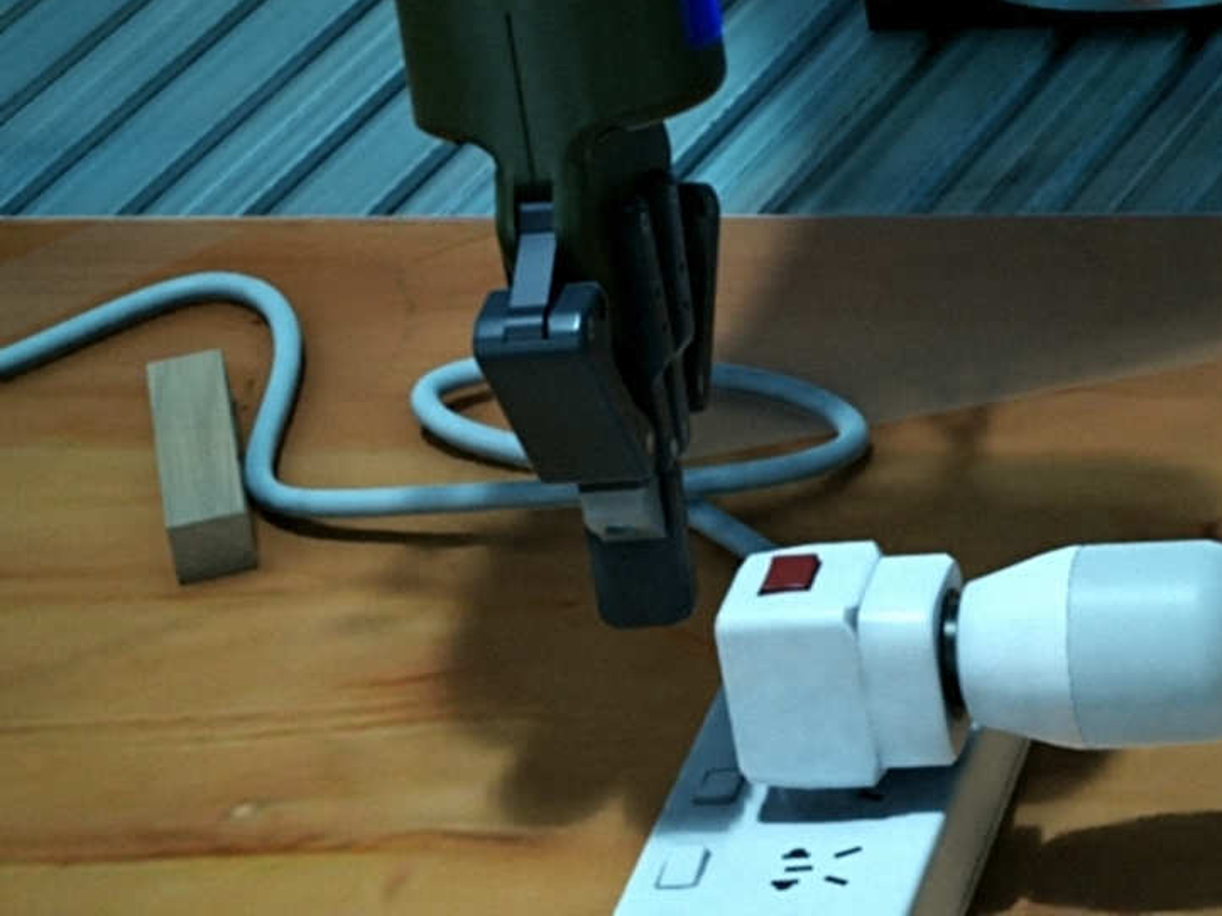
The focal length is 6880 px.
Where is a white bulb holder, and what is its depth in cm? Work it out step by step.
Pixel: (818, 724)
Edges: (834, 544), (853, 800)
Span in pixels = sqrt((853 - 834)^2 + (800 - 544)^2) = 257 px
Actual span ≈ 6.1 cm
Distance from the camera = focal length * actual span / span in pixels = 6880 * 6.1 / 257 = 163.3 cm
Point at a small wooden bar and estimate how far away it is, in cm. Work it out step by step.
Pixel: (218, 517)
Edges: (159, 472), (241, 460)
Span in pixels = sqrt((241 - 159)^2 + (472 - 460)^2) = 83 px
Actual span ≈ 2.3 cm
Distance from the camera = focal length * actual span / span in pixels = 6880 * 2.3 / 83 = 190.7 cm
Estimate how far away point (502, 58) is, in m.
1.581
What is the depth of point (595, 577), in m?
1.646
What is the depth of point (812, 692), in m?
1.615
